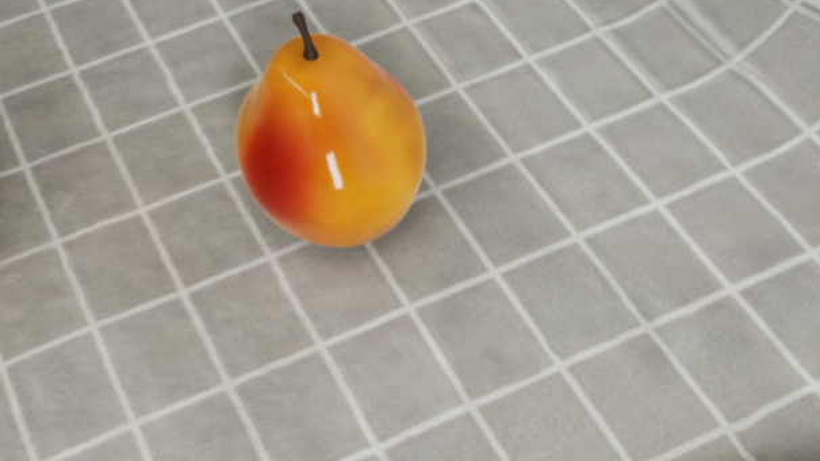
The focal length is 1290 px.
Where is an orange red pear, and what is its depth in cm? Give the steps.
Location: (321, 165)
Edges: (247, 92), (413, 199)
Size in the image = √((413 − 247)² + (199 − 92)²) = 197 px
Physical size ≈ 7.8 cm
Depth = focal length × physical size ÷ size in the image = 1290 × 7.8 ÷ 197 = 51.1 cm
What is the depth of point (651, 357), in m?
0.485
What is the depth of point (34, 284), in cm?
53.4
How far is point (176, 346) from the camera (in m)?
0.507
